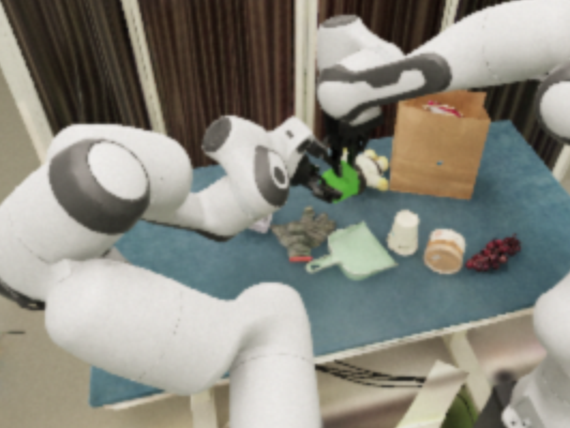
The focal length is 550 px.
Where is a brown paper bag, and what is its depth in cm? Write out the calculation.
Position in the image: (457, 174)
Edges: (394, 136), (484, 146)
Span in the image = √((484 − 394)² + (146 − 136)²) = 91 px
Real span ≈ 20.6 cm
Depth = focal length × real span ÷ span in the image = 550 × 20.6 ÷ 91 = 124.5 cm
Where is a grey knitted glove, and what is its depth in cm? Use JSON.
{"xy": [292, 234], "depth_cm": 130.0}
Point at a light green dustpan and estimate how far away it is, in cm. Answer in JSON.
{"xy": [350, 240], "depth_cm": 131.0}
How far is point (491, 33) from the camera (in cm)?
73.8
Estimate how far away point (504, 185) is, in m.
1.451
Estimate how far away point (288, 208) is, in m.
1.383
